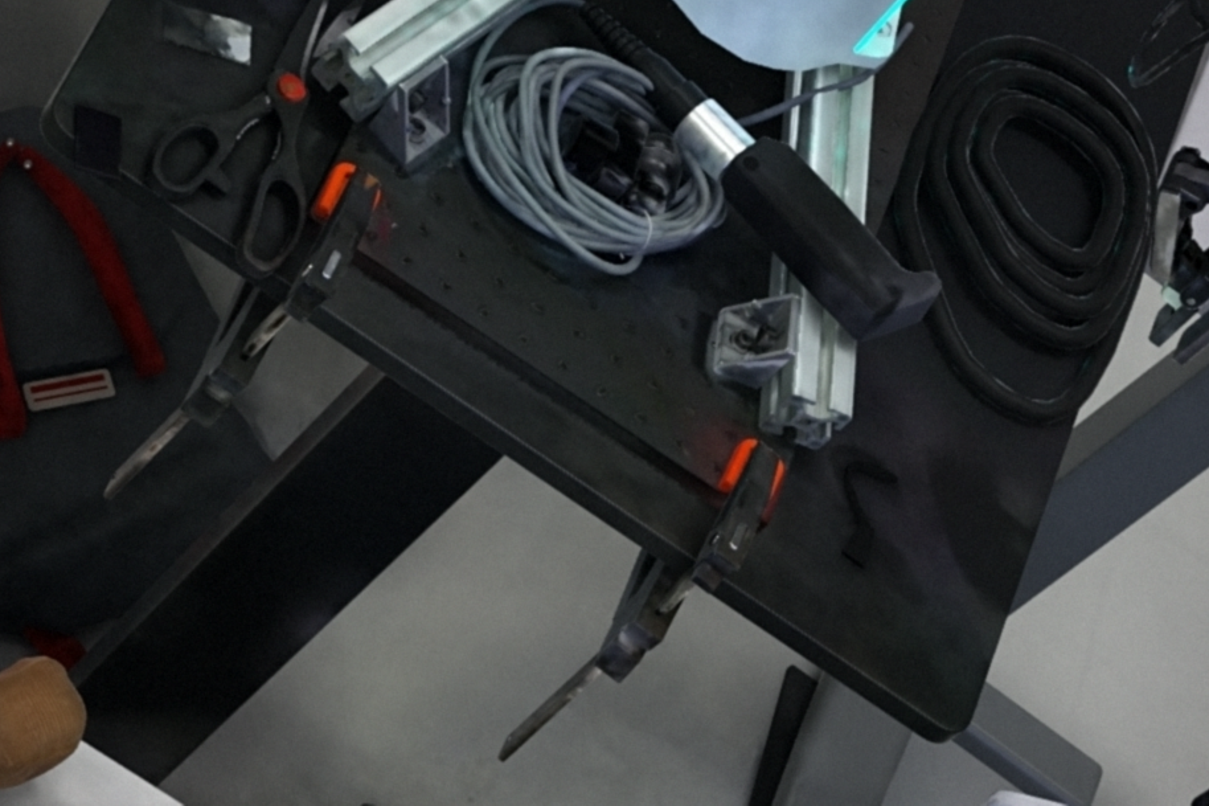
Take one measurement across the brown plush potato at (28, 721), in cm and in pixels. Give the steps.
Real size ≈ 6.5 cm
Edge pixels: (28, 657), (28, 780)
Size in the image = 780 - 657 = 123 px
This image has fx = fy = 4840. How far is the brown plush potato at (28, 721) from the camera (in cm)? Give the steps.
Depth = focal length * real size / size in the image = 4840 * 6.5 / 123 = 255.8 cm
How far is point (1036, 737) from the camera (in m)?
3.591
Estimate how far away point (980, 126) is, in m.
2.826
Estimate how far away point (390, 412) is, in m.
2.693
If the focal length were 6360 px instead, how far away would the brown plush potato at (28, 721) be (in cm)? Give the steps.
Depth = focal length * real size / size in the image = 6360 * 6.5 / 123 = 336.1 cm
